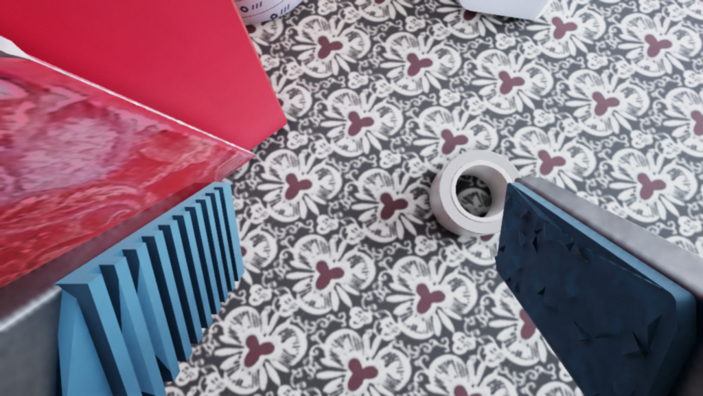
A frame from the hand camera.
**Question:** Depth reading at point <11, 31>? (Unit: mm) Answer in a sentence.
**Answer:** I'd estimate 69 millimeters.

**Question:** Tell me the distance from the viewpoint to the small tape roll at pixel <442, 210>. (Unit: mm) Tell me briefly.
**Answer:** 147 millimeters, roughly.

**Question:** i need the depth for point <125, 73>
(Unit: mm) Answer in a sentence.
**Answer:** Point <125, 73> sits about 92 millimeters away.

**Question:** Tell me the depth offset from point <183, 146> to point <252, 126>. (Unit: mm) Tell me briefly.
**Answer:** 31 millimeters farther.

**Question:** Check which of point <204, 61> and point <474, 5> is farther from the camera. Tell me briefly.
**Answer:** Point <474, 5>.

